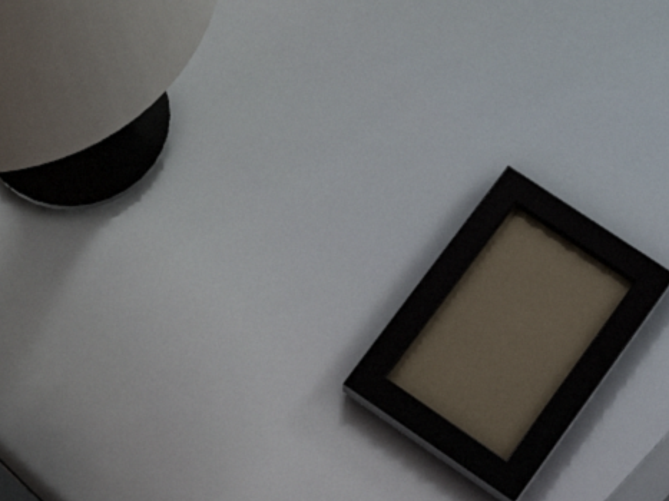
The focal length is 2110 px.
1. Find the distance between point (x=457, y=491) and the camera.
109.7 centimetres
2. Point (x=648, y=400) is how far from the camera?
111.3 centimetres
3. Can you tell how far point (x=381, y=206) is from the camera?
115.4 centimetres
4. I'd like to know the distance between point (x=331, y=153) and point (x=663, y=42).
20.0 centimetres
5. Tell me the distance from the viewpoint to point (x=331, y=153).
116.6 centimetres
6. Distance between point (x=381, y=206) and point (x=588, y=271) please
11.8 centimetres
